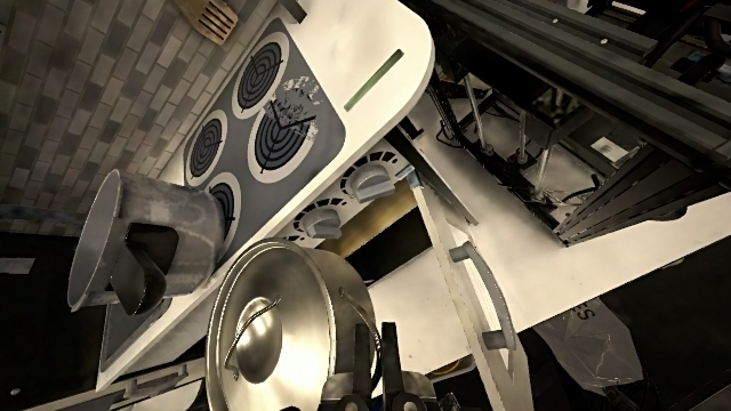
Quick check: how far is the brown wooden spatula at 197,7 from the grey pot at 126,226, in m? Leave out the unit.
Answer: 0.263
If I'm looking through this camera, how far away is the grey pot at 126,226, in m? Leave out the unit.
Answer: 0.176
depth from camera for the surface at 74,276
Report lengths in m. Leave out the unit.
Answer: 0.215
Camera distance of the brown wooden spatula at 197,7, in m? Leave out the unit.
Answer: 0.264
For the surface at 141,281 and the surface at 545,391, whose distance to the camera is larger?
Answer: surface at 545,391
